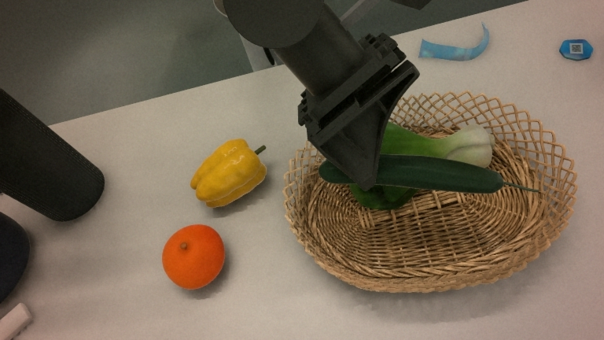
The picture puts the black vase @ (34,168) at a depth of 45.2cm.
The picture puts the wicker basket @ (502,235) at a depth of 41.5cm.
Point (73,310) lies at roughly 46.8cm from the camera.
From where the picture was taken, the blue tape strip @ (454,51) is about 56.7cm away.
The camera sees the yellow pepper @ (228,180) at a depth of 46.2cm.
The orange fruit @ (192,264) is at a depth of 41.8cm.
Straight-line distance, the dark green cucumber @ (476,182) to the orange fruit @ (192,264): 30.7cm.
